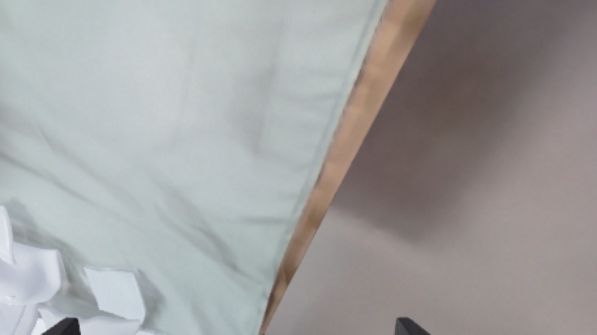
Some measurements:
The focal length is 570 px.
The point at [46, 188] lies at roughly 54.4cm from the camera.
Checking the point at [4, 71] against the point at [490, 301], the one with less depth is the point at [4, 71].
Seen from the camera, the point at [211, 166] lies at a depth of 43.9cm.
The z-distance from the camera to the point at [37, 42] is 42.8cm.
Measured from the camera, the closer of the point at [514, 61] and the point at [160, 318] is the point at [160, 318].
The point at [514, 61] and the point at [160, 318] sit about 59.8cm from each other.
